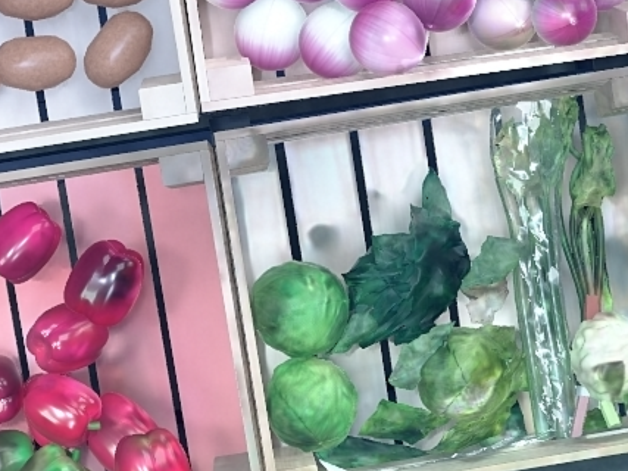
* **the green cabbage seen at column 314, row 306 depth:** 9.4 ft
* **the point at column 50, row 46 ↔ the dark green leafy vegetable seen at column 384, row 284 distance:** 1.4 ft
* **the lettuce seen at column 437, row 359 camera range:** 9.4 ft
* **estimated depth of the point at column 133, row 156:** 9.2 ft
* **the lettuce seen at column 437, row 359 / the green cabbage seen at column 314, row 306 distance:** 0.4 ft
